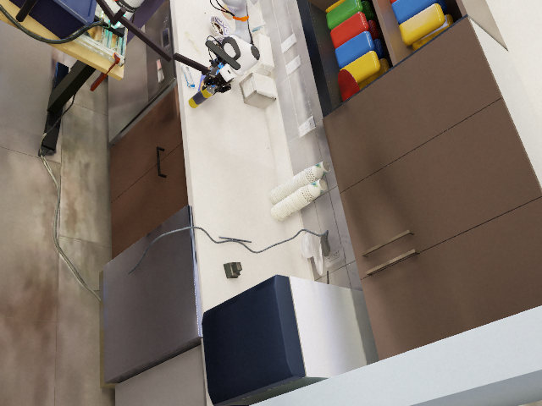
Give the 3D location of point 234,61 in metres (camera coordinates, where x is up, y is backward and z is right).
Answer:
(0.581, -2.385, -0.151)

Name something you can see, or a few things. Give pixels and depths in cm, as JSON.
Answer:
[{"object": "patterned bowl", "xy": [212, 19], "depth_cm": 338.3}, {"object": "yellow can", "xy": [207, 92], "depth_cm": 283.1}]

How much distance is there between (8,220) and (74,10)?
44.30 inches

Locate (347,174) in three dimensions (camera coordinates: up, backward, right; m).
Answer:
(0.115, -2.353, 0.310)

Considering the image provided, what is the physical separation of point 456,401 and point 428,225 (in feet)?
2.024

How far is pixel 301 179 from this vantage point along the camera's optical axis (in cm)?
289.3

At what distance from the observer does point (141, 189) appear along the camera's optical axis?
3.060 metres

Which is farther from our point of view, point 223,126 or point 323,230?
point 223,126

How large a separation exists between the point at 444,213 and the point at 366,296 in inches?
16.61

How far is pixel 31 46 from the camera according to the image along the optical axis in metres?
3.526

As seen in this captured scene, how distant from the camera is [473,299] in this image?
1.841 meters

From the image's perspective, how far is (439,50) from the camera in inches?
85.26

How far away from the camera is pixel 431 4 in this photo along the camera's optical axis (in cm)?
245.9

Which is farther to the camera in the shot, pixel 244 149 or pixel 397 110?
pixel 244 149

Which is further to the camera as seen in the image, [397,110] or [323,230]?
[323,230]

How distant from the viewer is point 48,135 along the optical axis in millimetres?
3173

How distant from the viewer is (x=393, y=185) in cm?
217.4

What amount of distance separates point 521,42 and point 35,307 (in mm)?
2474
